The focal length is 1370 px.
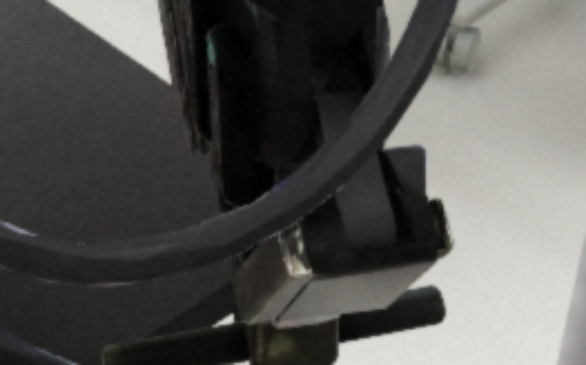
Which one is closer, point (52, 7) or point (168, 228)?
point (168, 228)

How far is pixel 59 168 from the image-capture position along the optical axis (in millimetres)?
464

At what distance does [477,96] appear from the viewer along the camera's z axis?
1.733 m

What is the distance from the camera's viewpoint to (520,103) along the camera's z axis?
172.4cm

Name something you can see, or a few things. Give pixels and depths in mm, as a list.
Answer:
- black rod (174, 352): 335 mm

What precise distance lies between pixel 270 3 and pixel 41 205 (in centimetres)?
22.8

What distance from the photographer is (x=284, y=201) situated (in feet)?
0.496

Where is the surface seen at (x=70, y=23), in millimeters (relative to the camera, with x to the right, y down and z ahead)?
(-87, -62, 530)

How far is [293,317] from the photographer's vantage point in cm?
28.8

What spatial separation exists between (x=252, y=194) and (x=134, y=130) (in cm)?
19.7

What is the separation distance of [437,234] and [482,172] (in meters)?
1.388

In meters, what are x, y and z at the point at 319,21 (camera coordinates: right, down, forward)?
(0.005, -0.028, 0.241)

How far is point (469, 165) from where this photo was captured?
1635mm

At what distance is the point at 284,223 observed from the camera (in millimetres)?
152

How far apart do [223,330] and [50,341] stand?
3.37 inches

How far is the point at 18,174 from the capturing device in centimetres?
46.1
